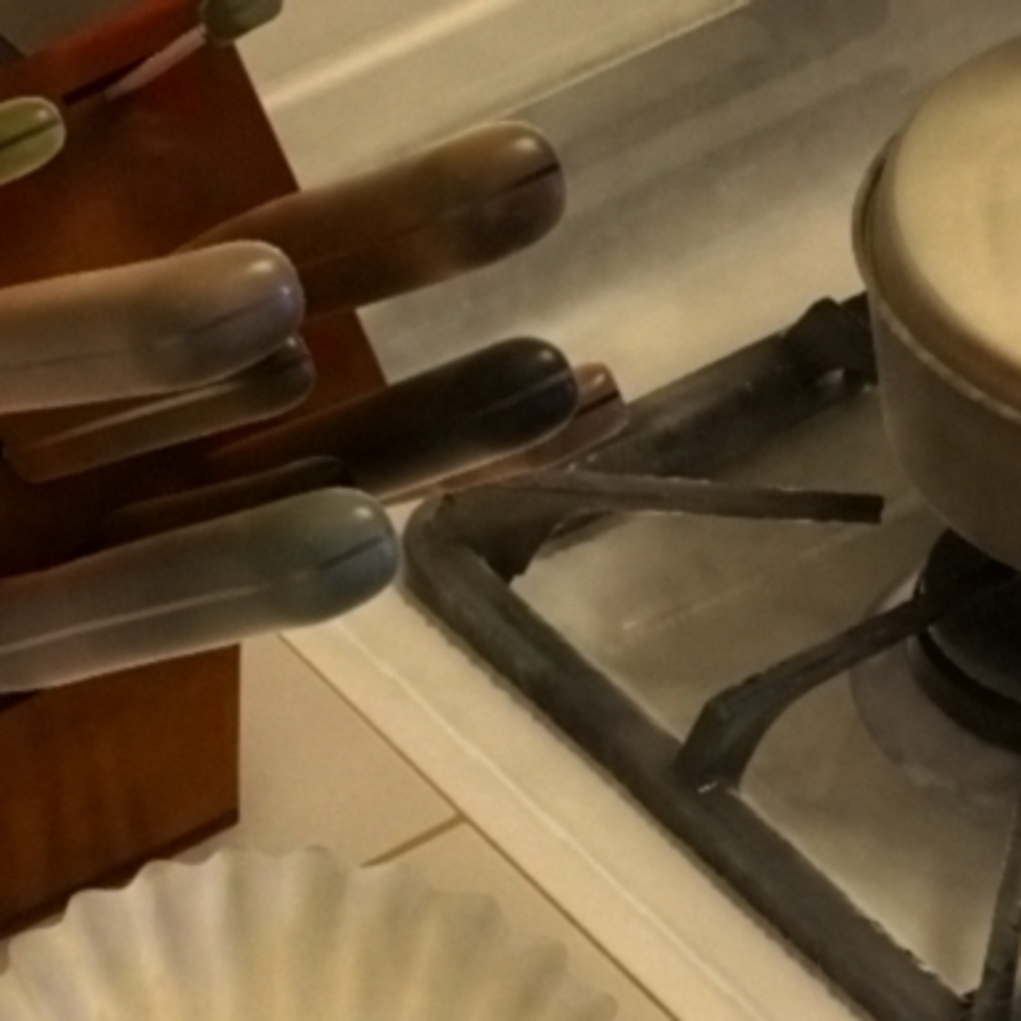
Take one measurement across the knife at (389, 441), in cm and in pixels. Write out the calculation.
True size ≈ 2.0 cm
Endpoints: (370, 390), (408, 490)
Size in pixels = √((408 - 370)² + (490 - 390)²) = 107 px
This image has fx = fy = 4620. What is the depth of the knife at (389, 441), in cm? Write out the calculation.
Distance from the camera = focal length · true size / size in pixels = 4620 · 2.0 / 107 = 86.4 cm
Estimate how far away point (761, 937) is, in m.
1.064
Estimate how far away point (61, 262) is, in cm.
91.2
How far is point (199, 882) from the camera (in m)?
1.000
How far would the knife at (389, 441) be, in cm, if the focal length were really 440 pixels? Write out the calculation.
Distance from the camera = focal length · true size / size in pixels = 440 · 2.0 / 107 = 8.2 cm
